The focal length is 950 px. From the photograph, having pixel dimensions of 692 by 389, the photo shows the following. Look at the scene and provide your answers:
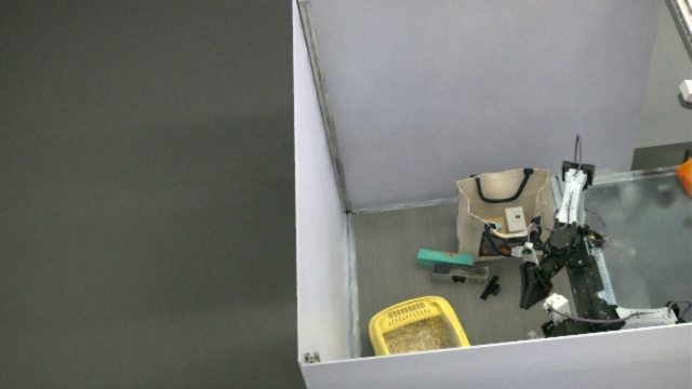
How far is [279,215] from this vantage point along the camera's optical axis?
4.520m

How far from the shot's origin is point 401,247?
3341 millimetres

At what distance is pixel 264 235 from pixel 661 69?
1899 millimetres

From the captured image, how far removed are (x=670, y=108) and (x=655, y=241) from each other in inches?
25.25

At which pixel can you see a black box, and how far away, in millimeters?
(477, 272), 3171 millimeters

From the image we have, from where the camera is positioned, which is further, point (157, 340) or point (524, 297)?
point (157, 340)

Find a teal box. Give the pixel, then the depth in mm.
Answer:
(446, 258), 3225 mm

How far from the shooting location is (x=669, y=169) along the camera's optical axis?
340.1 centimetres

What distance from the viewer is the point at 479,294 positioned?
10.403 feet

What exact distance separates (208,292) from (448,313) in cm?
159.1

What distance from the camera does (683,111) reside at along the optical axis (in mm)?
3569

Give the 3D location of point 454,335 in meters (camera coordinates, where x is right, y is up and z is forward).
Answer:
(0.349, -0.453, 3.053)

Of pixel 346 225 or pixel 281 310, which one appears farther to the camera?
pixel 281 310

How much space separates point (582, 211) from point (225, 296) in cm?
181.3

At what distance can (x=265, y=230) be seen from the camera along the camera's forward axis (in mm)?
4471

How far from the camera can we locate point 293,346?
4.036 meters

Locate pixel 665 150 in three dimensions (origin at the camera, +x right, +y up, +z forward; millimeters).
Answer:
(1176, 161, 3503)

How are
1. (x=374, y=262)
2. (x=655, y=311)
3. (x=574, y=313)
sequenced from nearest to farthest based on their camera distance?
(x=655, y=311) → (x=574, y=313) → (x=374, y=262)

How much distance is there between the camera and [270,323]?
4126 millimetres
